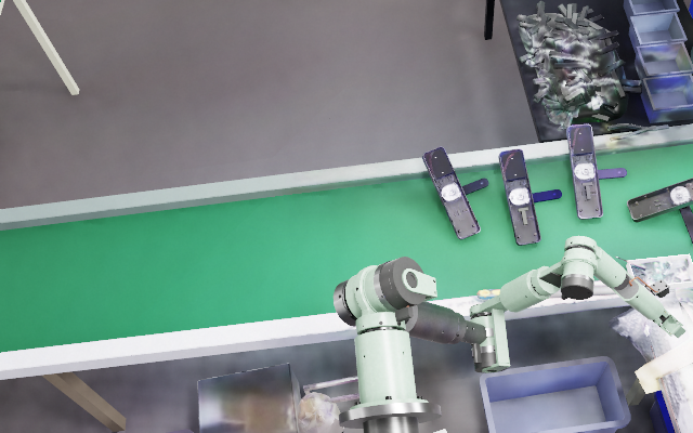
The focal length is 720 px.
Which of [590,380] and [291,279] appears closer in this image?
[291,279]

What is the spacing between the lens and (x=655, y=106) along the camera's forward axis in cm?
201.1

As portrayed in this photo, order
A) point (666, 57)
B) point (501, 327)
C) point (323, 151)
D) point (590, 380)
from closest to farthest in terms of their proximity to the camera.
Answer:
point (501, 327) → point (666, 57) → point (590, 380) → point (323, 151)

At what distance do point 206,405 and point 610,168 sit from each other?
1.36 meters

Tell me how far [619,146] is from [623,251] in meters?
0.31

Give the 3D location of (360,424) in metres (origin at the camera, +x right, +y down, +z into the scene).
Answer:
(0.022, 0.344, 1.194)

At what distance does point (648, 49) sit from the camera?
6.766 feet

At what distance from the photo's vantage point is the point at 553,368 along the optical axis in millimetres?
2149

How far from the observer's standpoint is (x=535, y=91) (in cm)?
209.4

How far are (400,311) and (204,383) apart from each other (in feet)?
4.01

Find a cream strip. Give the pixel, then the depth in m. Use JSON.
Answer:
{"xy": [656, 369], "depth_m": 1.607}

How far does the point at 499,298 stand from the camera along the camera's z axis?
147.3 centimetres

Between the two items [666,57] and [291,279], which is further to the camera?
[666,57]

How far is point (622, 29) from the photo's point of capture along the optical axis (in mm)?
2189

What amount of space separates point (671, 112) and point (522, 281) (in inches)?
33.95

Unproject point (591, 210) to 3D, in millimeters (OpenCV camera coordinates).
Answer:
(624, -15, 1844)

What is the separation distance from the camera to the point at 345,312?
49.78 inches

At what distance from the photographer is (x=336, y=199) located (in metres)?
1.96
